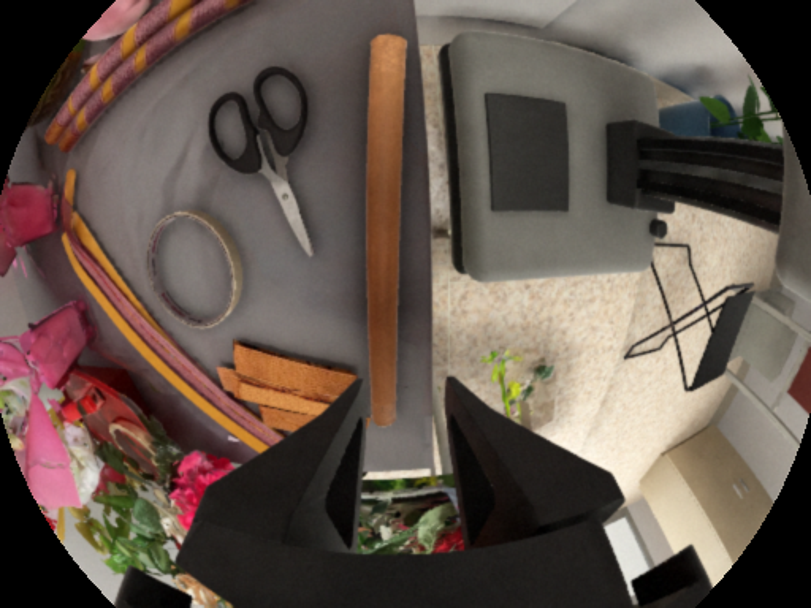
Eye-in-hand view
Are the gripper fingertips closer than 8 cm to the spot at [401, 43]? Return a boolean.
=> False
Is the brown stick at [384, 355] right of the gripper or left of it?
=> Left.
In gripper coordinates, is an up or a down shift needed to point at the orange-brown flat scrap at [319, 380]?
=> Down.
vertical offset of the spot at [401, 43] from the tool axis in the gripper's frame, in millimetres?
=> Up by 152 mm.
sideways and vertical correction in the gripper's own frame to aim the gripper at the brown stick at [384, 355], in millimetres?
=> Left by 11 mm / down by 23 mm.
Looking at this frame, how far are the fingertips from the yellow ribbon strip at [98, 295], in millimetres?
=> ~280 mm.
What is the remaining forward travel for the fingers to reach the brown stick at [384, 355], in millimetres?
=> ~56 mm.
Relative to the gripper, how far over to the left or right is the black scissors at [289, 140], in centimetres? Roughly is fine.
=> Left by 6 cm.
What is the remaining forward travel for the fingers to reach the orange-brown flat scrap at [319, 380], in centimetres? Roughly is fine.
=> ~6 cm.
